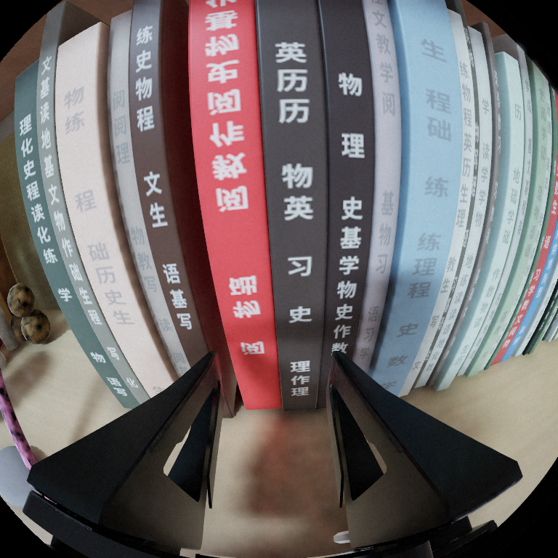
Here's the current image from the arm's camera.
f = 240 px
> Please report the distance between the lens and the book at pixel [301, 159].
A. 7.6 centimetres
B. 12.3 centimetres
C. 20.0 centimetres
A. 7.6 centimetres
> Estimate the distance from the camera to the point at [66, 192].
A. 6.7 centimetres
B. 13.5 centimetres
A. 6.7 centimetres
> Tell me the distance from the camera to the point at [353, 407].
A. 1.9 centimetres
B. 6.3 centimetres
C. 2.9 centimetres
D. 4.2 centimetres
B. 6.3 centimetres
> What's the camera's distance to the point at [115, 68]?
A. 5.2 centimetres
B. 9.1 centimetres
A. 5.2 centimetres
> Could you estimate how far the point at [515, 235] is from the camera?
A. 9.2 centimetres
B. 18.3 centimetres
A. 9.2 centimetres
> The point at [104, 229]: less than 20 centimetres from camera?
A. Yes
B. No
A. Yes
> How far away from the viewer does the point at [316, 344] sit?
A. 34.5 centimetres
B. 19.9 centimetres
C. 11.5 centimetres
C. 11.5 centimetres
